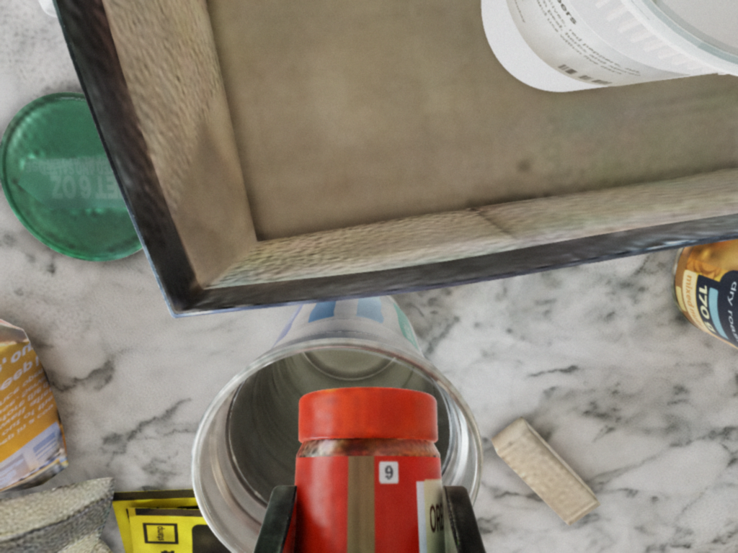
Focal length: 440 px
From where this photo was taken, how far away is the wooden block near (x=525, y=450)? The wooden block near (x=525, y=450) lies at roughly 10.6 inches from the camera.
Is point (x=452, y=464) nearer than 15 inches to the camera or not? Reply YES or NO. YES
closest to cam between point (x=604, y=487) and point (x=529, y=253)? Comparing point (x=604, y=487) and point (x=529, y=253), the smaller distance from the camera belongs to point (x=529, y=253).
Which is at less depth: point (x=286, y=69) or point (x=605, y=292)? Depth-wise, of point (x=286, y=69) and point (x=605, y=292), the nearer is point (x=286, y=69).
depth of point (x=679, y=510) The camera's distance to point (x=679, y=510) comes out to 11.9 inches.
How far back from the lens is point (x=208, y=243)? The image puts point (x=208, y=243) at a depth of 6.9 inches.
Please determine how far apart the wooden block near (x=525, y=450) and point (x=604, y=487) are. In the real scene, the wooden block near (x=525, y=450) and point (x=604, y=487) are separated by 3.0 inches, point to point.
